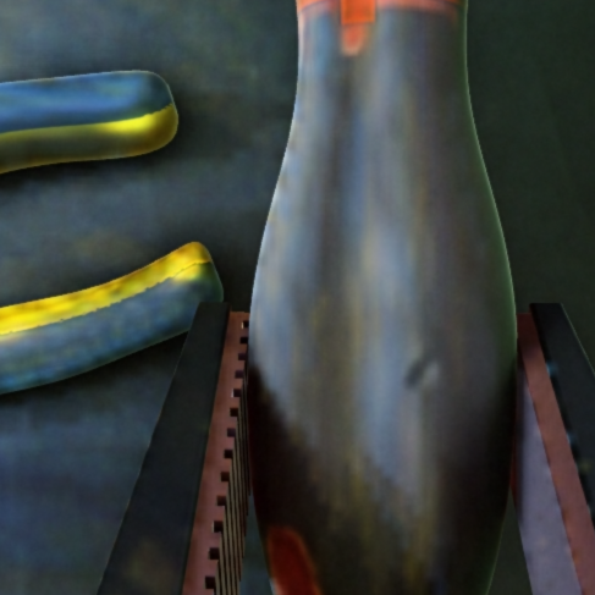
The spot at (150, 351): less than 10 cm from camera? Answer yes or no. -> no
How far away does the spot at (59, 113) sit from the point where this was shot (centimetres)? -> 19.6 cm
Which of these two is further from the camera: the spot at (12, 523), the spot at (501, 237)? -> the spot at (12, 523)
